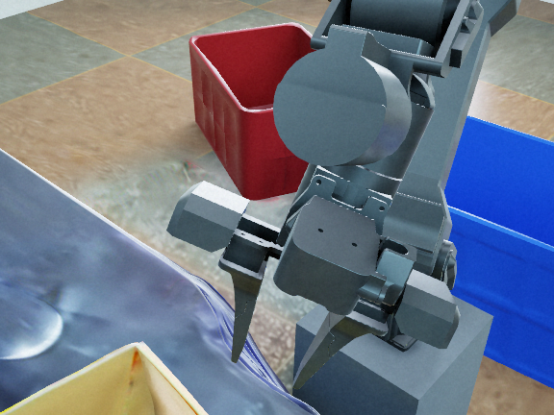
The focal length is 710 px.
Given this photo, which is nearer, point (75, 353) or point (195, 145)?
point (75, 353)

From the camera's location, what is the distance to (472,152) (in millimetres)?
1865

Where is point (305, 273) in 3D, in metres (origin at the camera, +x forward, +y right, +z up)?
(0.374, 0.015, -0.035)

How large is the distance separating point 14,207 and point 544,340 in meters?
1.156

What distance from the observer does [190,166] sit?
2279 millimetres

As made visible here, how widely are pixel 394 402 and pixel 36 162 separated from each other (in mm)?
1889

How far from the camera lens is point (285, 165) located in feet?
6.863

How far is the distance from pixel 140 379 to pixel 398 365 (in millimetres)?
282

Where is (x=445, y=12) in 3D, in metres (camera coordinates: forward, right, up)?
(0.399, 0.095, 0.110)

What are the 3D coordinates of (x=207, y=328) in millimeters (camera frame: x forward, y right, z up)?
(673, -66, -115)

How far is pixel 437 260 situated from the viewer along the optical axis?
1.958 feet

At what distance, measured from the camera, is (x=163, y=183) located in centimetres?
219.5

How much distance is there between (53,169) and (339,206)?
1.988 metres

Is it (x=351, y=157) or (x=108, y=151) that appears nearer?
(x=351, y=157)

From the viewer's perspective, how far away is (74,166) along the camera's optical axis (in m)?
2.268

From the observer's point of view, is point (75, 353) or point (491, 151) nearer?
point (75, 353)

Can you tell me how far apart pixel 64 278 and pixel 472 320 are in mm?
414

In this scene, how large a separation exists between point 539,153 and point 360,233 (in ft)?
4.872

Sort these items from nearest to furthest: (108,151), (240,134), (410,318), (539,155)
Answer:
1. (410,318)
2. (539,155)
3. (240,134)
4. (108,151)

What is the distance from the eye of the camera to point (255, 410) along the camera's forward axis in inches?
23.46

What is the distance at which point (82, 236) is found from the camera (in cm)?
78.2

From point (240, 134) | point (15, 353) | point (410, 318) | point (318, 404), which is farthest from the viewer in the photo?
point (240, 134)

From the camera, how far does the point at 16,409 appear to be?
403 millimetres
